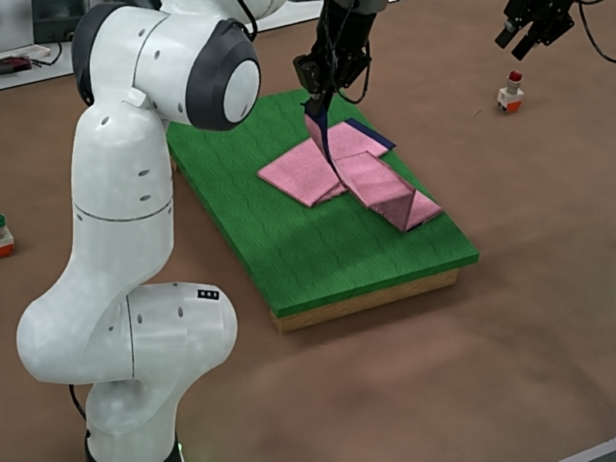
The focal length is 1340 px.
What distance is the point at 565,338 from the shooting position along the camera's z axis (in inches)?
83.88

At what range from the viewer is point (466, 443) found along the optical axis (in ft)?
6.382

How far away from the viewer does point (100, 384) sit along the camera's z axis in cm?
164.9

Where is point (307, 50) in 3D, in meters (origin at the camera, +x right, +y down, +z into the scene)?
(-0.001, -0.364, 2.701)

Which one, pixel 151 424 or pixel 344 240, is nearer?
pixel 151 424

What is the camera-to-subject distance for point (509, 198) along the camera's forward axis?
7.853 feet

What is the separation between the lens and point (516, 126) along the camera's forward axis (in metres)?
2.565

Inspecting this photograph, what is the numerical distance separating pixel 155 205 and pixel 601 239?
1.118 metres

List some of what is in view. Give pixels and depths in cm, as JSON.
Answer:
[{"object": "red button switch", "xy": [513, 100], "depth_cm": 258.2}]

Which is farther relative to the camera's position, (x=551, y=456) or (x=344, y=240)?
(x=344, y=240)

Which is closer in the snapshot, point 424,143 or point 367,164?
point 367,164

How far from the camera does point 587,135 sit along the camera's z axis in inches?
100.95

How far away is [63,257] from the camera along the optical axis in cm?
217.5

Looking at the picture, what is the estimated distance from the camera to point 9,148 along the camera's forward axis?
7.791 ft

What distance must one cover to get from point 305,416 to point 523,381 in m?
0.348

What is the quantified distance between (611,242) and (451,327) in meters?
0.383

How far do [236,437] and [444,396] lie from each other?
0.327 meters

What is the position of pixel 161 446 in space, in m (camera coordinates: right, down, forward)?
(-0.182, 0.267, 1.660)
